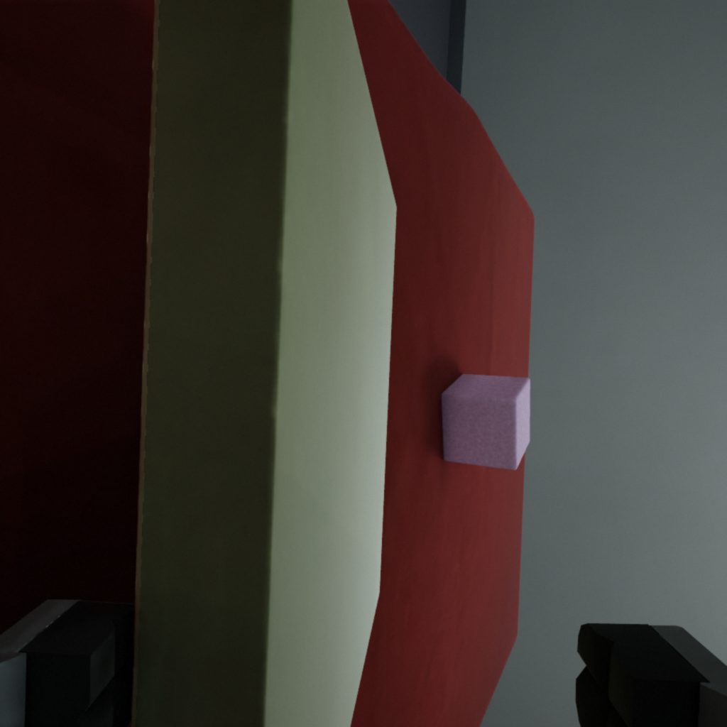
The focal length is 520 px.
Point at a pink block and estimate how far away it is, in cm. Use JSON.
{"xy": [491, 413], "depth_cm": 39.6}
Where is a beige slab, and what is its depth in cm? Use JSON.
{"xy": [292, 302], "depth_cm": 7.9}
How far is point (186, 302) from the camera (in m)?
0.075
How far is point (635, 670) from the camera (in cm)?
6.9
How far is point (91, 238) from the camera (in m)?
0.140
